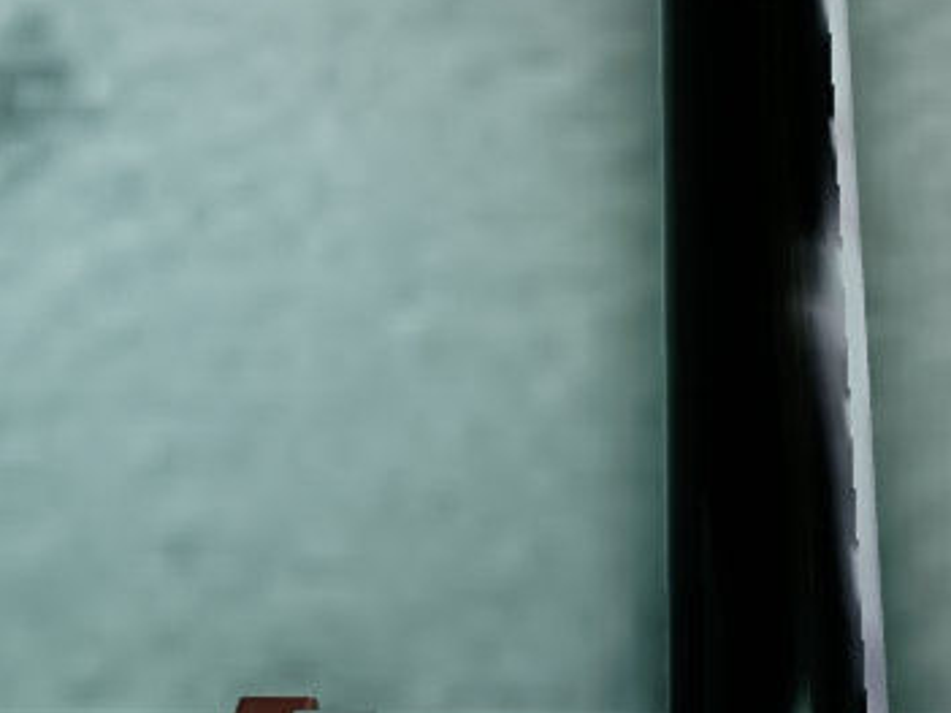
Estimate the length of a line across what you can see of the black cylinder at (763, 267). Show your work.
Physical size ≈ 1.1 cm
Endpoints: (661, 271), (861, 265)
Size in the image = sqrt((861 - 661)^2 + (271 - 265)^2) = 200 px
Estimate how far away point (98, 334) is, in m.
0.137
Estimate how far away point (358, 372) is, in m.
0.135
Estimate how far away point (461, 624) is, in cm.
12.8
